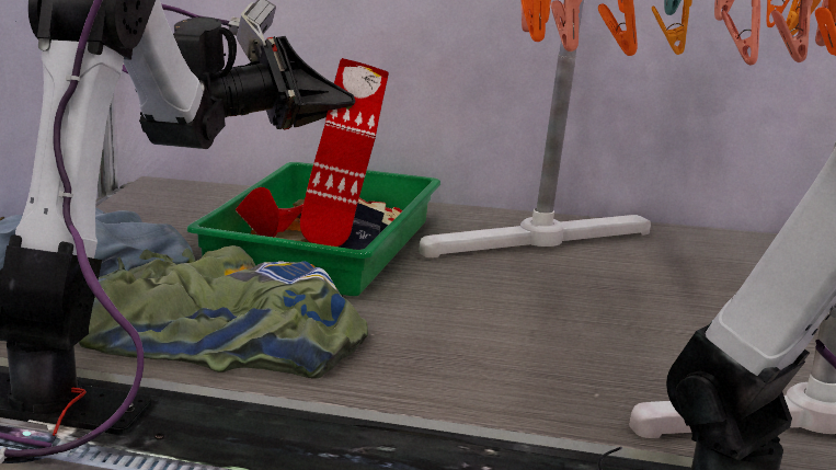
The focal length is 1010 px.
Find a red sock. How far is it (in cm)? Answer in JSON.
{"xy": [338, 172], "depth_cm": 126.9}
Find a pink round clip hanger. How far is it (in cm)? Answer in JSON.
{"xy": [531, 13], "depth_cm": 112.1}
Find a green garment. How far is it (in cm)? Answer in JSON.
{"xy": [308, 336], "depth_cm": 104.1}
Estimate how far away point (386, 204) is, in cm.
153.0
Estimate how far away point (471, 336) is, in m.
1.134
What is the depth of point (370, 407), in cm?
98.1
